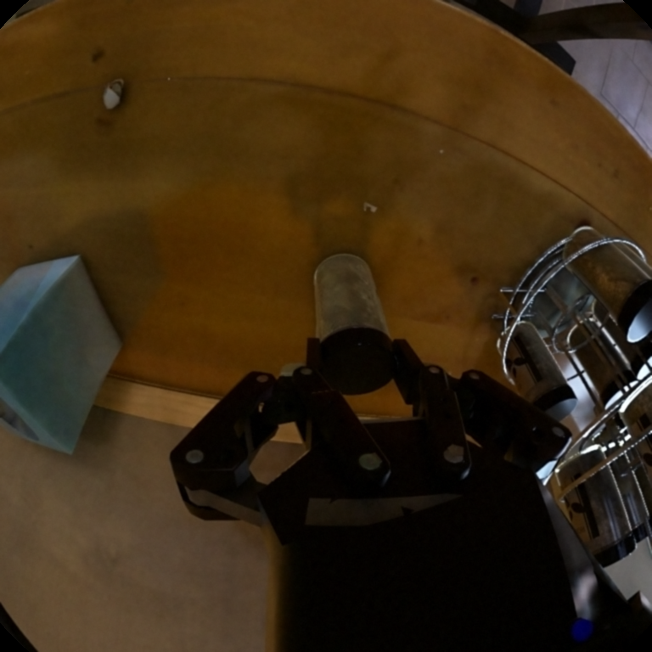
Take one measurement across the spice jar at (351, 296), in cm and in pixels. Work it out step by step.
Actual size ≈ 4.0 cm
Endpoints: (315, 300), (377, 294)
Apparent size = √((377 - 315)² + (300 - 294)²) = 62 px
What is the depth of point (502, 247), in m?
0.209
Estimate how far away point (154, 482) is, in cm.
24.0
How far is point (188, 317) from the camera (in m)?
0.252
